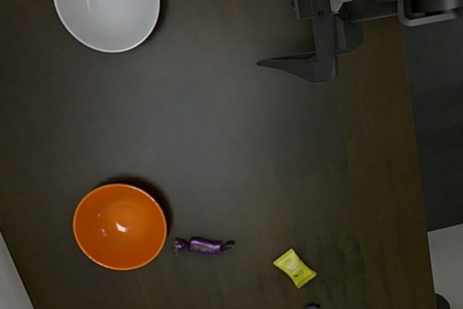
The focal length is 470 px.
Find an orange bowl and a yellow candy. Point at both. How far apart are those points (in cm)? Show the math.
Orange bowl: pixel (117, 242), depth ≈ 66.0 cm
Yellow candy: pixel (293, 269), depth ≈ 70.5 cm
Offset across the image ≈ 25.3 cm
Depth offset = 70.5 − 66.0 = 4.5 cm
Total distance = √(offset across the image² + depth offset²) = √(25.3² + 4.5²) = 25.7 cm
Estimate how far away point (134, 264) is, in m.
0.64
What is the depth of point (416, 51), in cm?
113.5
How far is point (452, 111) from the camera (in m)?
1.19
